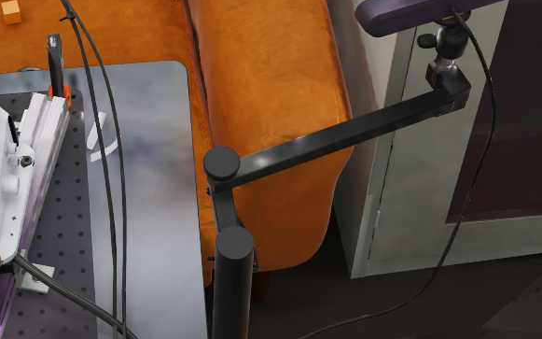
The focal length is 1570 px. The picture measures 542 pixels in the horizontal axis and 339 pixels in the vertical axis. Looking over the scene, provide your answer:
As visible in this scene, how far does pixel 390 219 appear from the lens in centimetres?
259.5

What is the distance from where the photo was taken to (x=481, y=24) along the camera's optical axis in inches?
85.12

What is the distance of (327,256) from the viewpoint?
9.121 feet

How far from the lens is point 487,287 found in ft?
9.066

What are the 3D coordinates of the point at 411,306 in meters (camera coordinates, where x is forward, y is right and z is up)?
(2.736, 0.243, -0.237)

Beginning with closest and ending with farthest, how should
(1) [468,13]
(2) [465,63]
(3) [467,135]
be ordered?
(1) [468,13] < (2) [465,63] < (3) [467,135]

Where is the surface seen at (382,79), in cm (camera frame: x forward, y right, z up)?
(228.2, 16.1, 12.9)

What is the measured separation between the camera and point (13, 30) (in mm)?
2474

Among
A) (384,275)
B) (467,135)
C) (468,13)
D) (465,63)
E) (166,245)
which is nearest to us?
(468,13)

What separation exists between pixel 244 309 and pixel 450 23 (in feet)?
1.115

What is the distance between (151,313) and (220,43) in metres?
0.593

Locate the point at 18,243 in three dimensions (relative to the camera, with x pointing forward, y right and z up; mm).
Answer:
(1832, -296, -86)

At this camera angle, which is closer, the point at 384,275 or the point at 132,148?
the point at 132,148

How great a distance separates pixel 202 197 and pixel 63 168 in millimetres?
415

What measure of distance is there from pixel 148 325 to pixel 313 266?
92.2cm

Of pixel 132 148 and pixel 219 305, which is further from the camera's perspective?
pixel 132 148

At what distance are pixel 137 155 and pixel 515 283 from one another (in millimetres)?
999

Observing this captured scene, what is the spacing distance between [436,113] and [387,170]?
0.885 meters

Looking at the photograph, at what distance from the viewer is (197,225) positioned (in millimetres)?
1947

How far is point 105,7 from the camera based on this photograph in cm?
250.7

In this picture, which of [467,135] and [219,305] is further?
[467,135]

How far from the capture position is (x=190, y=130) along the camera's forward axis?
79.52 inches

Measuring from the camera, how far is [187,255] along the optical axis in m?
1.924
